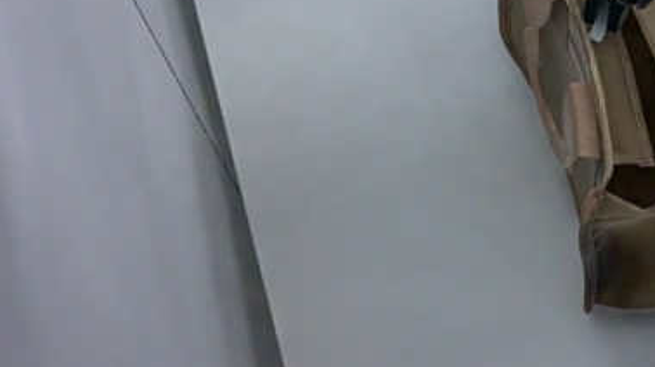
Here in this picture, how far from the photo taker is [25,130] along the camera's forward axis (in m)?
0.67

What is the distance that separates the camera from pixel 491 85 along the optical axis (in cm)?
120.5

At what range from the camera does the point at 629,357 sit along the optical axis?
3.642 feet

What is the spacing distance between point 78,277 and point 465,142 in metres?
0.54

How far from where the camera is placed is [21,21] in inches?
28.23

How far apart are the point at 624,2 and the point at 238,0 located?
1.271 ft

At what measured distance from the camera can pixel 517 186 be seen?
1.17 meters

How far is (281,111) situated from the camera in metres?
1.22

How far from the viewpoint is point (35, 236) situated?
640mm

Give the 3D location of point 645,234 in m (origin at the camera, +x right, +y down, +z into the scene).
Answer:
(0.204, 0.033, 1.037)

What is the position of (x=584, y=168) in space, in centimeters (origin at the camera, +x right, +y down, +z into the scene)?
(17.8, -1.0, 112.0)

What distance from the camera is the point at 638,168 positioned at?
1.14 m

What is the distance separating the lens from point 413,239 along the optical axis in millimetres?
1167

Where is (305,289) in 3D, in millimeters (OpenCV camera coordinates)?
(-15, 76, 1165)
